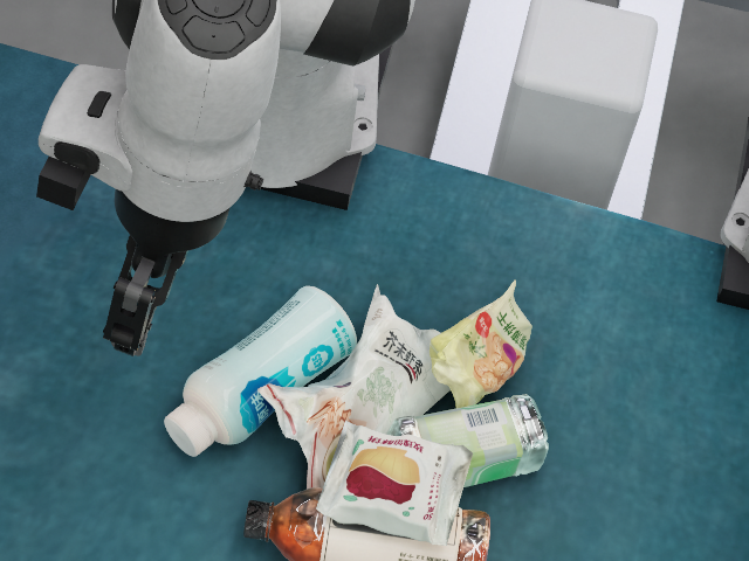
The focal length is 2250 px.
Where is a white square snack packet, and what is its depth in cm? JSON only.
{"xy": [423, 477], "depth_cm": 174.0}
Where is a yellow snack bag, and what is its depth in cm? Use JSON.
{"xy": [504, 337], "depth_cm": 184.2}
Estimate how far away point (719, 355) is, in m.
1.922
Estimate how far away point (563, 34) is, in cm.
204.1
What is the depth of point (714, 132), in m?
2.960
